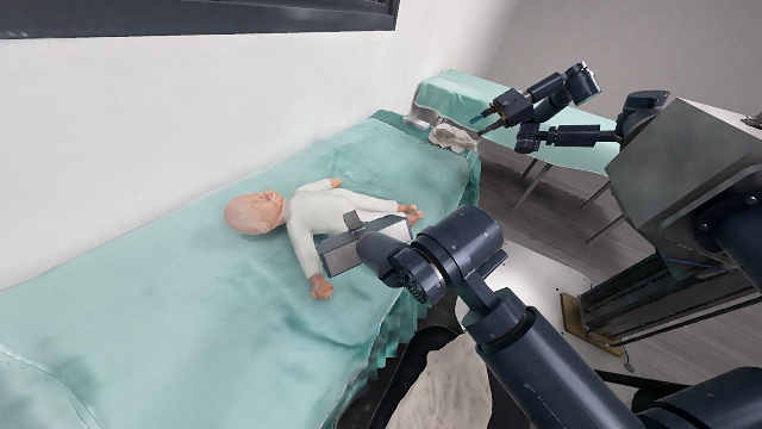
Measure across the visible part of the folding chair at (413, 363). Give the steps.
Real size ~ 32.8 cm
Edges: (371, 417), (443, 325)
Size in pixels = sqrt((443 - 371)**2 + (417 - 325)**2) = 117 px
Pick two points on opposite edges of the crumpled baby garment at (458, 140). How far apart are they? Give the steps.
Real size ~ 25.7 cm
Edges: (429, 131), (476, 146)
Size in pixels = sqrt((476 - 429)**2 + (146 - 131)**2) = 49 px
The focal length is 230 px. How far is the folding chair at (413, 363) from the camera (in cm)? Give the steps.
Distance = focal length * real size / size in pixels = 230 * 32.8 / 117 = 64.5 cm
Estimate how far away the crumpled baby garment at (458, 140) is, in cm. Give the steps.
Distance = focal length * real size / size in pixels = 230 * 25.7 / 49 = 120.6 cm
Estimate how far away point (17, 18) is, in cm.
32.7
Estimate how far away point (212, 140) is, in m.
0.638
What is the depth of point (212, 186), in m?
0.702
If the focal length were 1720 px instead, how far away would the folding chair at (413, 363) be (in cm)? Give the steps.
Distance = focal length * real size / size in pixels = 1720 * 32.8 / 117 = 482.2 cm
